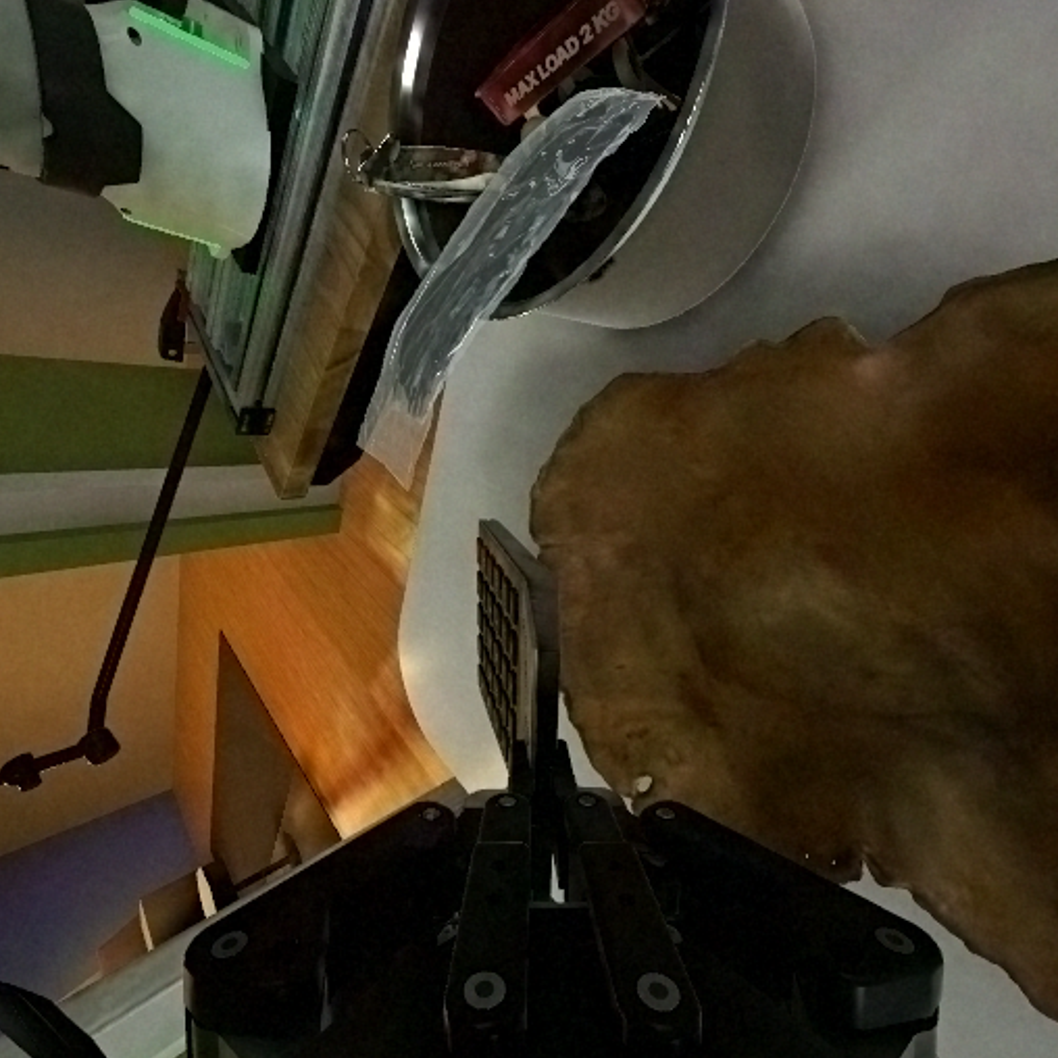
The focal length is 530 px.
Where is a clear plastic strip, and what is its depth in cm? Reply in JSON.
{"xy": [607, 123], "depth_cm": 21.8}
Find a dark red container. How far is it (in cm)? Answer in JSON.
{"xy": [557, 51], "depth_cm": 21.9}
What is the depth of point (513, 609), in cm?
20.5
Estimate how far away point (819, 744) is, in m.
0.23
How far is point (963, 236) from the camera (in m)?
0.20
